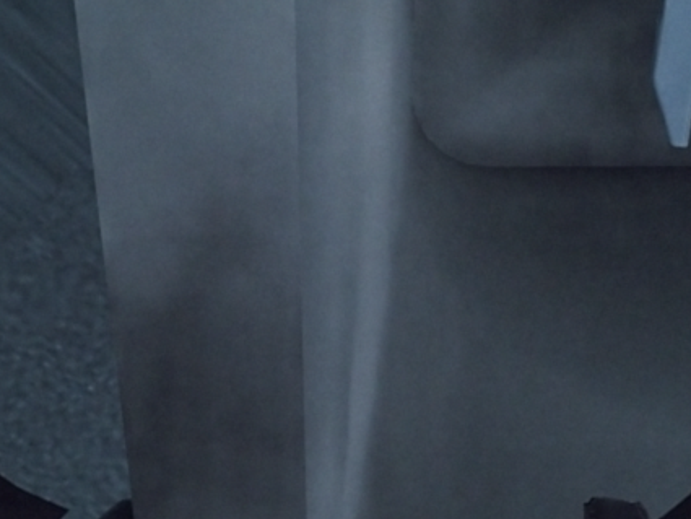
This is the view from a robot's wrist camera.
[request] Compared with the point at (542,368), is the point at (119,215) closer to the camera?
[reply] yes
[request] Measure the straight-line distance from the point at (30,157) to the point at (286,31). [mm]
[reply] 687
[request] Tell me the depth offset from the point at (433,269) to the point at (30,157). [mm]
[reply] 506
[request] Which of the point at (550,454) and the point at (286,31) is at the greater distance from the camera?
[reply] point at (550,454)
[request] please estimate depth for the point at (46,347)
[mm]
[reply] 798
